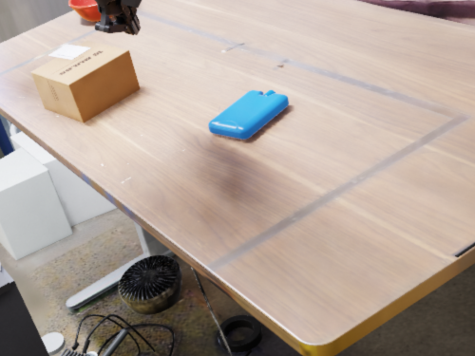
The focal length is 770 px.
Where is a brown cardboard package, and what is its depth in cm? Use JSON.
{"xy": [78, 94], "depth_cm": 149.9}
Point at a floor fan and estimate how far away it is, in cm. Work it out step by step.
Location: (157, 284)
Edges: (122, 300), (181, 271)
Size in pixels = √((181 − 122)² + (300 − 271)²) = 66 px
True size ≈ 20.3 cm
Distance = focal length × true size / size in pixels = 770 × 20.3 / 66 = 236.8 cm
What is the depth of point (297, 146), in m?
1.251
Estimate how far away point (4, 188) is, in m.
2.681
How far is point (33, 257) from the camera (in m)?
2.825
